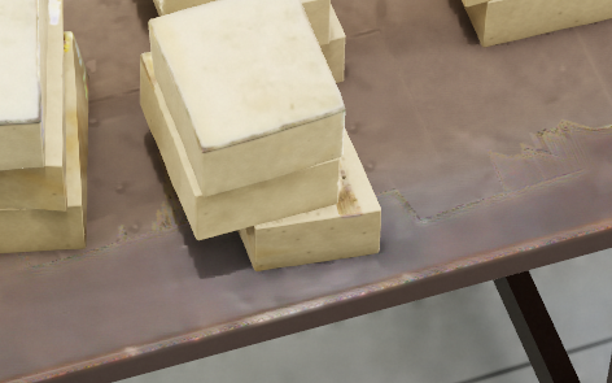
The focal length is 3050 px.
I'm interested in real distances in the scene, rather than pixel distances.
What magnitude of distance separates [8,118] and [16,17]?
0.075m

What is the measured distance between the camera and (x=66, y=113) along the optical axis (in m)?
1.929

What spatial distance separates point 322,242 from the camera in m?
1.907

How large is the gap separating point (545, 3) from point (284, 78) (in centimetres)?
25.4

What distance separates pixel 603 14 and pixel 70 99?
1.199ft

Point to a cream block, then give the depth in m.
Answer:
(218,87), 1.819 m

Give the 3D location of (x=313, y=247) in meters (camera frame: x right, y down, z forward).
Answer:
(0.004, 0.035, 1.910)

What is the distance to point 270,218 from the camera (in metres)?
1.880

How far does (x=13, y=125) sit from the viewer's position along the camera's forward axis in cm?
180.4

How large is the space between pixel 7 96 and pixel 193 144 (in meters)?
0.113

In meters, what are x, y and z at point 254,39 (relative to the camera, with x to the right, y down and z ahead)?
(-0.031, -0.091, 1.840)

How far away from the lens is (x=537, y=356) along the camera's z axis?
104.88 inches

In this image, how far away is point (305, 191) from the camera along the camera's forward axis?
1868 millimetres

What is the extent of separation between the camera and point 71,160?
1908 millimetres

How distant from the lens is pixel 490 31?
2012 millimetres
